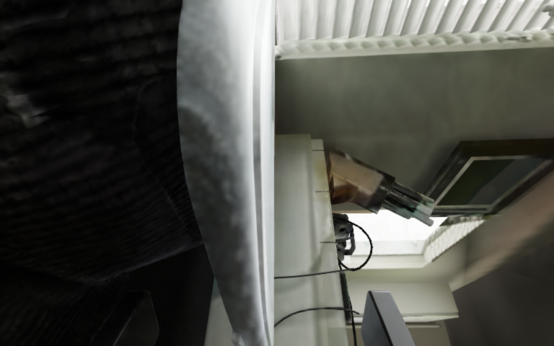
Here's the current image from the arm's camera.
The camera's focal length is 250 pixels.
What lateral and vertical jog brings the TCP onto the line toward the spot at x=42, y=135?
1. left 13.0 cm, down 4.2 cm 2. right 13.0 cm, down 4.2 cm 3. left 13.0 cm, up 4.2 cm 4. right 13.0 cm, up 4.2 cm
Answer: 3.
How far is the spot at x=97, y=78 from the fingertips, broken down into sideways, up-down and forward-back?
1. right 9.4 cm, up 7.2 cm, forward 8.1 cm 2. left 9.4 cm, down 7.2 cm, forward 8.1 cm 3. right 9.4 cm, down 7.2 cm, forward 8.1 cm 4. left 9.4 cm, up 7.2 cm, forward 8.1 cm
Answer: 4.
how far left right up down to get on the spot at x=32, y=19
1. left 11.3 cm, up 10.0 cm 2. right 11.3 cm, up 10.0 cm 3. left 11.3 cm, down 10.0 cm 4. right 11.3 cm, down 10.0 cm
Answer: 1.
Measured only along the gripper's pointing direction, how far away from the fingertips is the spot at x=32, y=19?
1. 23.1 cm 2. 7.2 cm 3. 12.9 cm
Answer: 2.
